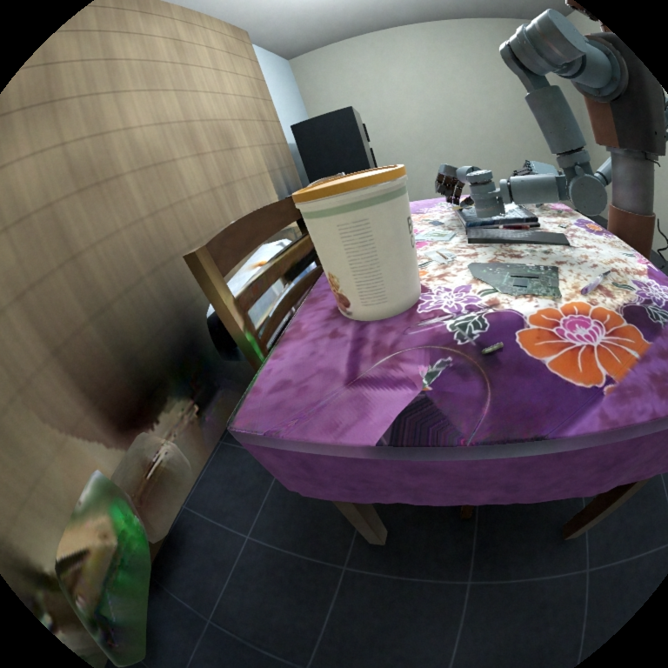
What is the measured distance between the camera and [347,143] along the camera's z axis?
213.5 cm

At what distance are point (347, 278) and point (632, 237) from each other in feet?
2.56

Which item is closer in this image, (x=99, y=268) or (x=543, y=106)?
(x=543, y=106)

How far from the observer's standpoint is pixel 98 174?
29.77 inches

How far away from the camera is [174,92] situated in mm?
1028

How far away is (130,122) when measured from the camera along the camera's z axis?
32.74 inches

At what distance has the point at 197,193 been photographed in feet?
4.31

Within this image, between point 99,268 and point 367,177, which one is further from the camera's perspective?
point 99,268

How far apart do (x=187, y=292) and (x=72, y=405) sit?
2.549ft

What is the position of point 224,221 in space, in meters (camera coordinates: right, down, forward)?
(-0.660, -0.681, 1.535)

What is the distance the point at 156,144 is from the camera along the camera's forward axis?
3.323 ft

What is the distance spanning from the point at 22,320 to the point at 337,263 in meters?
1.04

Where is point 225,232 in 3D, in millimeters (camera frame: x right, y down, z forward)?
(-194, -182, 461)

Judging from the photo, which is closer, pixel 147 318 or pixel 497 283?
pixel 497 283

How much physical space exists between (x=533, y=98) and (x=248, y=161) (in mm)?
1936

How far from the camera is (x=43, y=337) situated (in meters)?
0.60

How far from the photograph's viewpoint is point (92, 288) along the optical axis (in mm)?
800
